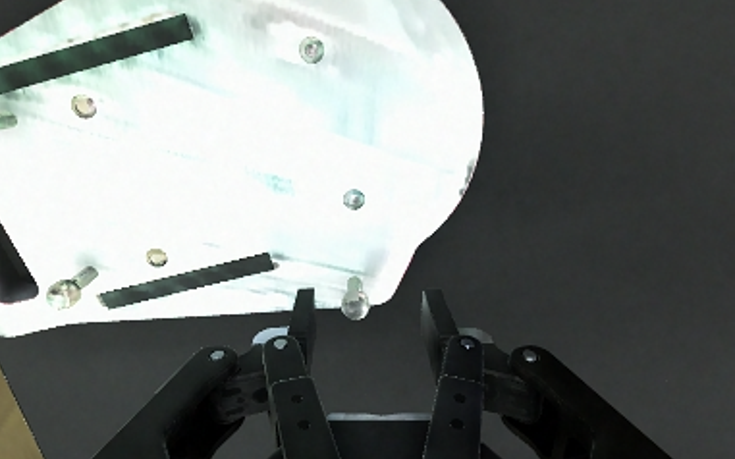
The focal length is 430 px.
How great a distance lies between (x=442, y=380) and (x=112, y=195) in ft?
0.57

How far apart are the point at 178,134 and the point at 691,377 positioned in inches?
13.33

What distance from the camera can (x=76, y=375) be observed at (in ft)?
0.85

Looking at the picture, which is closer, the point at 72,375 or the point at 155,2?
the point at 155,2

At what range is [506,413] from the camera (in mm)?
139

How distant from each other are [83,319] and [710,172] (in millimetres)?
342

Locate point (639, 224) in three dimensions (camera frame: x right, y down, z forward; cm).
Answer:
(15.0, -0.3, 24.2)

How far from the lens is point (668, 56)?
210 mm

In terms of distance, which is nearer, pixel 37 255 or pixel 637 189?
pixel 37 255

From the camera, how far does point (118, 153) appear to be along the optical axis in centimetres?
19.2

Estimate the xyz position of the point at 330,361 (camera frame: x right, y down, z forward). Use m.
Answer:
(-0.024, 0.082, 0.266)

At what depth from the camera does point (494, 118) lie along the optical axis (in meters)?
0.22

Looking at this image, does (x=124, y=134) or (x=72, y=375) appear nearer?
(x=124, y=134)

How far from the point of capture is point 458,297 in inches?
9.99

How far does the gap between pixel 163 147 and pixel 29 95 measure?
0.06 metres

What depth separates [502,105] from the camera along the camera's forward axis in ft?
0.70

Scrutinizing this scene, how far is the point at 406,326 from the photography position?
0.850 feet

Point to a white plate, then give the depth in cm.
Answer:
(236,137), 19.2 cm
